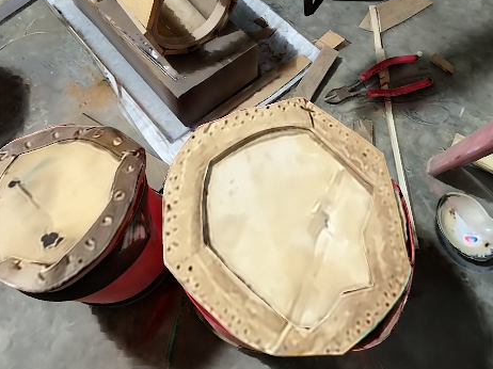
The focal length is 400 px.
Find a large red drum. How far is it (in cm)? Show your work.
Position in the image: (323, 254)
Edge pixels: (284, 100), (291, 357)
Apparent span = sqrt((291 - 284)**2 + (357 - 100)**2) = 257 px
Real span ~ 23.1 cm
Depth = focal length * real span / apparent span = 400 * 23.1 / 257 = 36.0 cm
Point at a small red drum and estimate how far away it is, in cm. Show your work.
Position in the image: (46, 221)
Edge pixels: (57, 301), (68, 123)
Apparent span = sqrt((68 - 57)**2 + (301 - 123)**2) = 178 px
Real span ~ 19.7 cm
Depth = focal length * real span / apparent span = 400 * 19.7 / 178 = 44.3 cm
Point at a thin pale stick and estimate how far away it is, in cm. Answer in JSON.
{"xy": [394, 142], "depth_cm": 71.1}
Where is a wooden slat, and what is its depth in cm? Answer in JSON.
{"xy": [307, 83], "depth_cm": 76.3}
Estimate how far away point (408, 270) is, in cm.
35.1
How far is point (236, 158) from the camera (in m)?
0.39
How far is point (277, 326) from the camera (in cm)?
32.6
